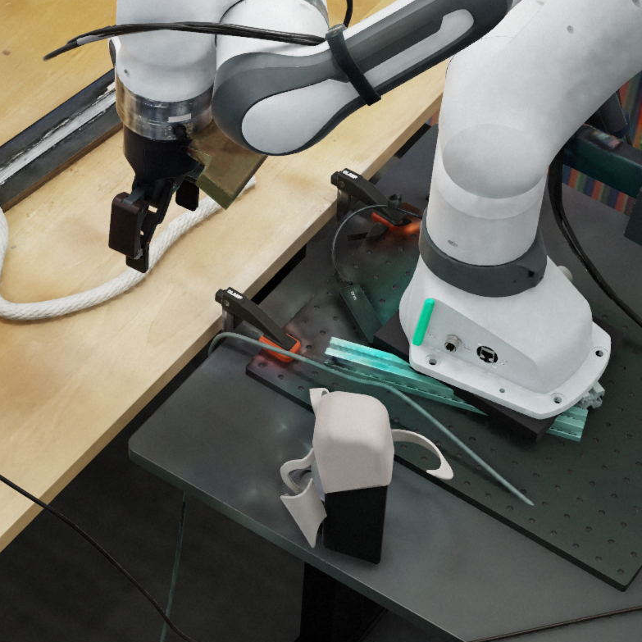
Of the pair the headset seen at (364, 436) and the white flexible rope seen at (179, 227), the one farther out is the white flexible rope.
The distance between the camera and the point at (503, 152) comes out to 1.92m.
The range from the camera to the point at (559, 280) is 2.20m.
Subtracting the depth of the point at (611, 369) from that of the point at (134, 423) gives 0.86m.
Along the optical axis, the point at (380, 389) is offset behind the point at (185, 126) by 0.38m.
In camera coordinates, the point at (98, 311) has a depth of 2.33m.
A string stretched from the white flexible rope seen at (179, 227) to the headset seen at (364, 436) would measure 0.51m.
